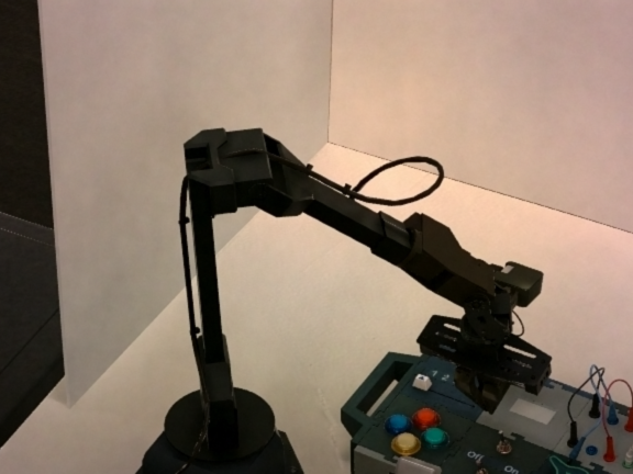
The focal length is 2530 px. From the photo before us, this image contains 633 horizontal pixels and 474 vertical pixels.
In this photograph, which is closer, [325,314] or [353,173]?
[325,314]

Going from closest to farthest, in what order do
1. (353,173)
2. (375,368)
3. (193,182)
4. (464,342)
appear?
(193,182) < (464,342) < (375,368) < (353,173)

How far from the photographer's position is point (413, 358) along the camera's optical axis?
3019 mm

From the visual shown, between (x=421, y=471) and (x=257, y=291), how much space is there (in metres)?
0.784

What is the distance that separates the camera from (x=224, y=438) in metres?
2.755

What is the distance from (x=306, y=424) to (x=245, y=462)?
0.296 metres

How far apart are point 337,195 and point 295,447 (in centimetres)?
48.1

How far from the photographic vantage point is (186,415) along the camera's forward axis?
110.65 inches

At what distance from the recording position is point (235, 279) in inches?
128.56

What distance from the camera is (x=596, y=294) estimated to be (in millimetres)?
3228

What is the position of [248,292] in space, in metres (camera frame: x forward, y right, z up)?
(3.244, -0.087, -0.071)

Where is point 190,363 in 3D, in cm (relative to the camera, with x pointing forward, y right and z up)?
(314.1, -15.6, -15.8)

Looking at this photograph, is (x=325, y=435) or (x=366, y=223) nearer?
(x=366, y=223)

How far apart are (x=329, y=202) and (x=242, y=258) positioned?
0.691 meters

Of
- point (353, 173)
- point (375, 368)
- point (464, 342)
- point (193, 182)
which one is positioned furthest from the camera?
point (353, 173)

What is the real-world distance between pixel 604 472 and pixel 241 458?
0.423 meters

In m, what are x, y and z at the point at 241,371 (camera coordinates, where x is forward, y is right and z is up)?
(3.128, -0.093, -0.166)

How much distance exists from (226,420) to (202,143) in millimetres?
328

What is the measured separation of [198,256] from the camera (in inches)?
103.41

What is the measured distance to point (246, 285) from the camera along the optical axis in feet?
10.678

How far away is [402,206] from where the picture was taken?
11.074 ft

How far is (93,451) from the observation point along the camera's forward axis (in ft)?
9.916

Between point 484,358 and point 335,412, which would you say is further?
point 335,412
